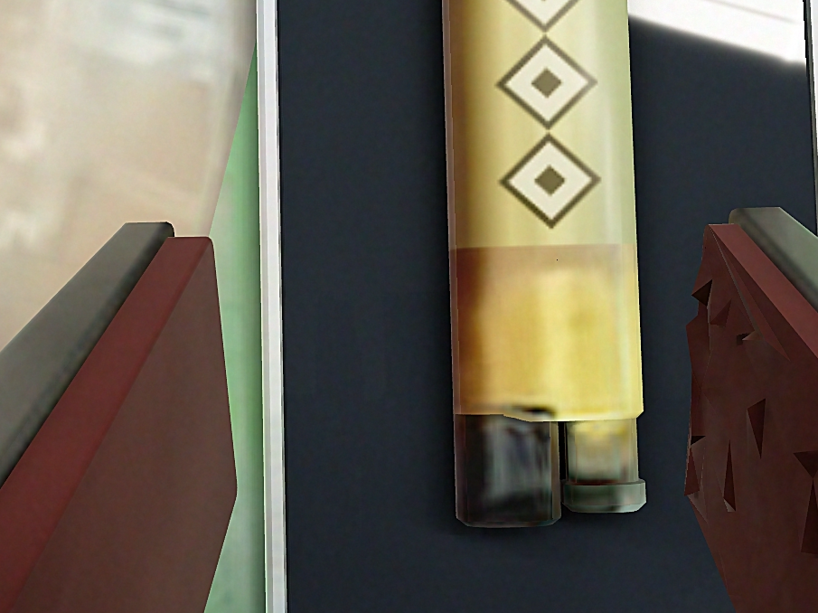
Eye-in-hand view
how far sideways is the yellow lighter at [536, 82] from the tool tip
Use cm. 1.3 cm right
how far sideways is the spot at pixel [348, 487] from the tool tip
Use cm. 1.1 cm left
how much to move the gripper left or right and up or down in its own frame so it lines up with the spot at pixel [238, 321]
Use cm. 2.8 cm left, 2.8 cm down
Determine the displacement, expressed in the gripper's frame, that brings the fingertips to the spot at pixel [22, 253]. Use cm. 6.0 cm left, 1.9 cm down, 7.5 cm forward
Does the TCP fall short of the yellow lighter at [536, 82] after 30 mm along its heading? Yes
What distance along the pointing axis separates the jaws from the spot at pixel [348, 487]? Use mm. About 51 mm
